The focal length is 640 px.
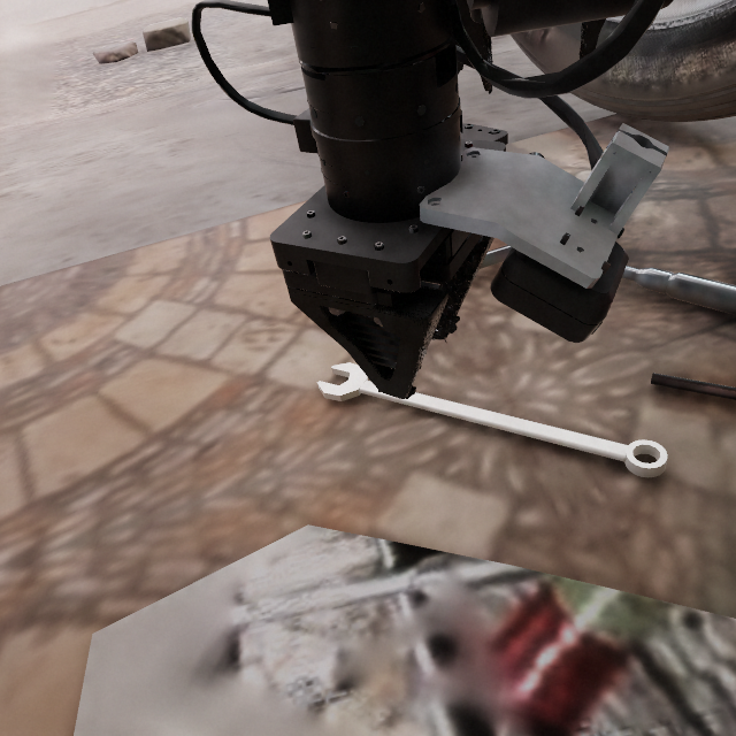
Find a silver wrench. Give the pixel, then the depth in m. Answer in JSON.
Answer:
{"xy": [354, 373], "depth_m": 0.418}

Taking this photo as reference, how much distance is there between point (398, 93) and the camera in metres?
0.22

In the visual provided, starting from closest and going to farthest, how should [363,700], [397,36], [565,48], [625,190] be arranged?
[397,36] < [625,190] < [363,700] < [565,48]

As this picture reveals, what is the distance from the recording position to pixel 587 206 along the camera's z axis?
239 millimetres

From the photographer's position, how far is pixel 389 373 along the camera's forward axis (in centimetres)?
31.1

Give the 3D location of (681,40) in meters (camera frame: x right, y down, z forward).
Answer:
(0.279, -0.291, 0.568)

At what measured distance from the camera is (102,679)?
0.937 feet

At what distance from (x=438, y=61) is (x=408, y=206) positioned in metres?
0.05

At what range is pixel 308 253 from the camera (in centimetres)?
24.4

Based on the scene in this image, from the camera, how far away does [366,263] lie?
23.3 centimetres

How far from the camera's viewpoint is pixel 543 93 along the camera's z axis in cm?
21.2

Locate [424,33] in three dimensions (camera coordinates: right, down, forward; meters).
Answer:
(0.019, -0.110, 0.209)

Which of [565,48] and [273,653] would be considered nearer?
[273,653]

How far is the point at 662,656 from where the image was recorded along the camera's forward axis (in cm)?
25.1

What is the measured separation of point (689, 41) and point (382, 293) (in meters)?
0.49

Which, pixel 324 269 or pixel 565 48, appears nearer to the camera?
pixel 324 269

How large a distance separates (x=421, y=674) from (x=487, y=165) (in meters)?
0.21

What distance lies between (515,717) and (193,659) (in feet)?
0.46
